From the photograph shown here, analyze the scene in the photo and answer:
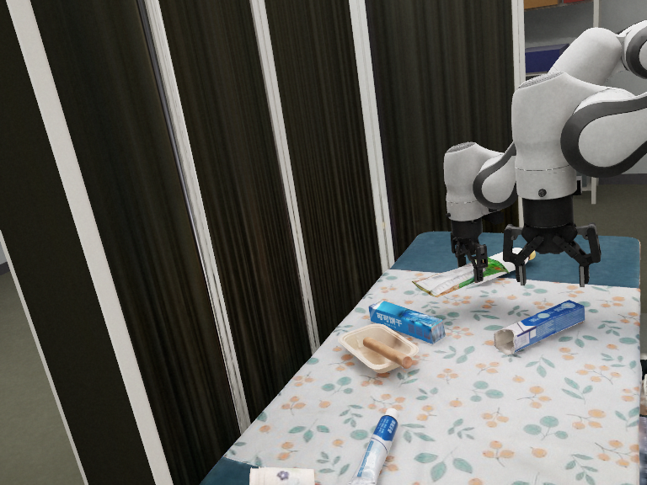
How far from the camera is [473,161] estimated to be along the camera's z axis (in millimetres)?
1367

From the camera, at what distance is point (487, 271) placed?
58.10 inches

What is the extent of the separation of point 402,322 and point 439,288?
0.418ft

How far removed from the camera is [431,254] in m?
1.906

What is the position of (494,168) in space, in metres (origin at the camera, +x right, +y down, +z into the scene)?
(0.370, -0.160, 1.272)

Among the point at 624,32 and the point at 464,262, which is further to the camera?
the point at 464,262

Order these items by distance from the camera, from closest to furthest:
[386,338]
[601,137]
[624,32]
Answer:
1. [601,137]
2. [624,32]
3. [386,338]

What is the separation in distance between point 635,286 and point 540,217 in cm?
78.6

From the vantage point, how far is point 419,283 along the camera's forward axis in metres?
1.512

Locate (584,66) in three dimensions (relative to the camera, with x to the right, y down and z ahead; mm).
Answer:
(529, -358, 1190)

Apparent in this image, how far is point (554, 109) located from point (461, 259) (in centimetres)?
73.4

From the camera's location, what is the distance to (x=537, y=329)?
1.315 metres

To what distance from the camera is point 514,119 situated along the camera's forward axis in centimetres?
87.6

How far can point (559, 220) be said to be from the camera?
89.6 centimetres

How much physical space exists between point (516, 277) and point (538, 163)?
21.3cm

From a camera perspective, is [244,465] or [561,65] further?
[561,65]

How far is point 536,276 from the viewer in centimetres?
164.9
